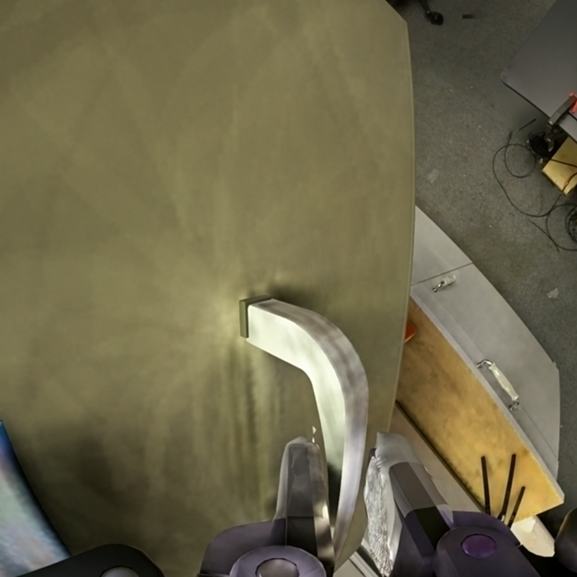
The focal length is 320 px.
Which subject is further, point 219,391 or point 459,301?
point 459,301

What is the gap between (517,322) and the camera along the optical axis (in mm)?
985

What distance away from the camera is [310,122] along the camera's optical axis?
0.254 ft

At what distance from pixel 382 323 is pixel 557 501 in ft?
2.342

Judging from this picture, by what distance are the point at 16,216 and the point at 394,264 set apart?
0.124 m

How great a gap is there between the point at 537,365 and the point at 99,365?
118.6 cm

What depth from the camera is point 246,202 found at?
0.068m

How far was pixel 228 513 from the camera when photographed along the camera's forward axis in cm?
7.9

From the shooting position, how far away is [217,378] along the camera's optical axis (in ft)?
0.230

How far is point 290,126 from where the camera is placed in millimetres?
73

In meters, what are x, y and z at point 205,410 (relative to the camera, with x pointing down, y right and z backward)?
(0.029, -0.020, -0.069)

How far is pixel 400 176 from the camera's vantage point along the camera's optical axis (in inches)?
4.68

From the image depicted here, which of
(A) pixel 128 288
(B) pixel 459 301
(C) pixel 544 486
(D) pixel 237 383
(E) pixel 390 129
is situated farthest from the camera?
(B) pixel 459 301

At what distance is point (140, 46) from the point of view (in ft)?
0.140

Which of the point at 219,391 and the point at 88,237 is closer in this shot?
the point at 88,237

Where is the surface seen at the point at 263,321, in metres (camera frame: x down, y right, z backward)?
(0.007, -0.005, -0.067)

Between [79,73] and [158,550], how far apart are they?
0.367 ft
